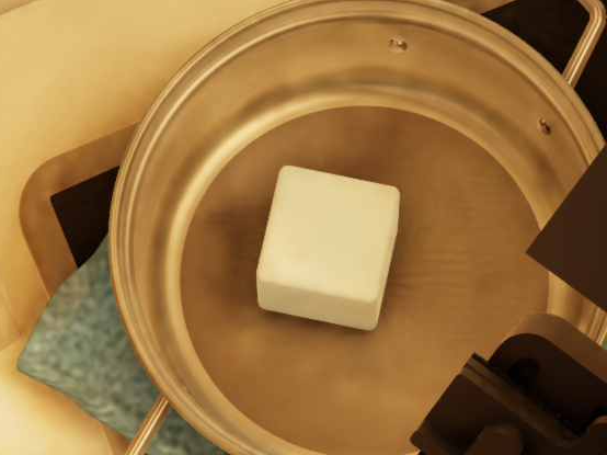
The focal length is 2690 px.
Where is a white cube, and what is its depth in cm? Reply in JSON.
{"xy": [312, 259], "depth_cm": 52.4}
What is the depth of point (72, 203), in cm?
56.5
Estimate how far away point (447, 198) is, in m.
0.552
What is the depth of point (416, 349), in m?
0.542
